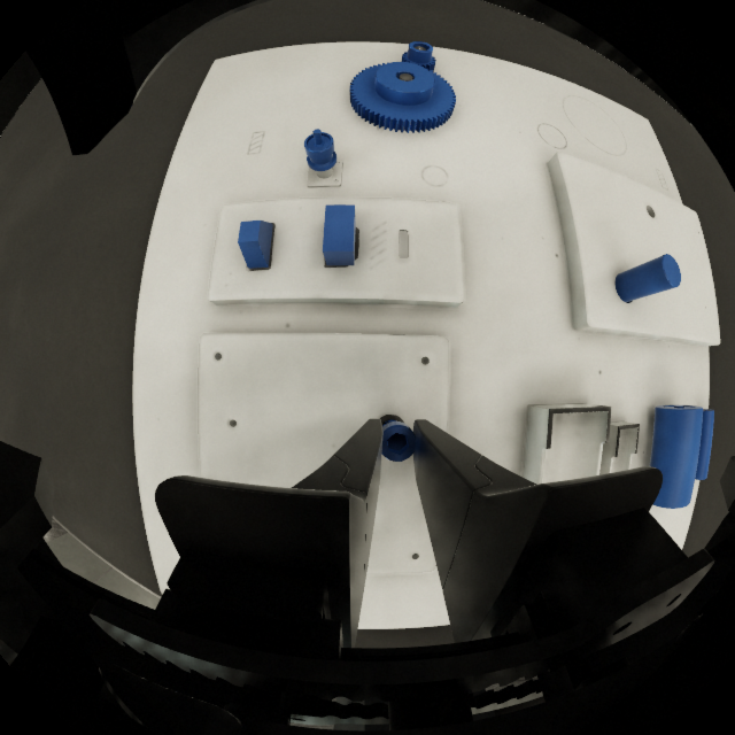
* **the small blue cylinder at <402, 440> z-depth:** 4.3 inches.
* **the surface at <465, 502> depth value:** 2.4 inches.
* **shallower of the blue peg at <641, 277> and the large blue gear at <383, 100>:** The blue peg.
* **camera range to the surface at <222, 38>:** 6.1 inches.
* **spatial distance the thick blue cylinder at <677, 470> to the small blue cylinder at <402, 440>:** 6.5 inches.
